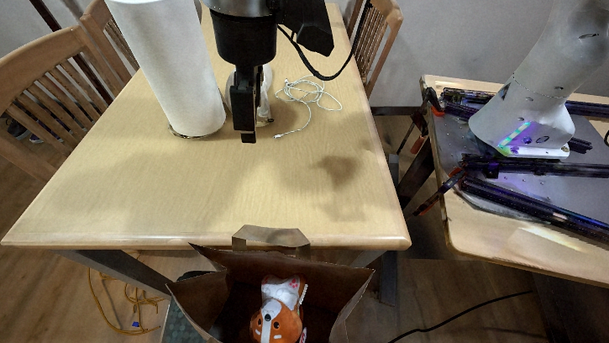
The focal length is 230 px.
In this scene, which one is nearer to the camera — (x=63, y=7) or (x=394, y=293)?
(x=394, y=293)

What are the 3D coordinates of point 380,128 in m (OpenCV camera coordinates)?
(0.569, -0.331, 1.788)

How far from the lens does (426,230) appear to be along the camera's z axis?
1.289 metres

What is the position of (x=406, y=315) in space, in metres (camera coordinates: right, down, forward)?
(0.445, 0.629, 1.039)

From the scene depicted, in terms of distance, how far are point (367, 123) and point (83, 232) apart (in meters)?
0.673

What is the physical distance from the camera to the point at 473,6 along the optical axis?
1.312 meters

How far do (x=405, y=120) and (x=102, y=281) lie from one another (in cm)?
210.7

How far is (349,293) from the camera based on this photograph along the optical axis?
49.0 cm

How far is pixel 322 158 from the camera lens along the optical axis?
0.562 m

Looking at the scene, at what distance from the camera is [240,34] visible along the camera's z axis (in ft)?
0.817

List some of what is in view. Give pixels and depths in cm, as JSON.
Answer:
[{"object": "white paper towel roll", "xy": [191, 108], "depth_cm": 51.3}, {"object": "chair", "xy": [37, 57], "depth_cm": 64.5}]

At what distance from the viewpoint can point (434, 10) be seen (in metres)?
1.316

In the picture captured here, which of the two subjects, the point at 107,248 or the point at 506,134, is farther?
the point at 506,134

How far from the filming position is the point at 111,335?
3.096 feet

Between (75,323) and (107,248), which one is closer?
(107,248)

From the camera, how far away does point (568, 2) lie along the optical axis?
0.421 meters

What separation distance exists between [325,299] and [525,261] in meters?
0.424

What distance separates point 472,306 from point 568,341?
0.302 meters
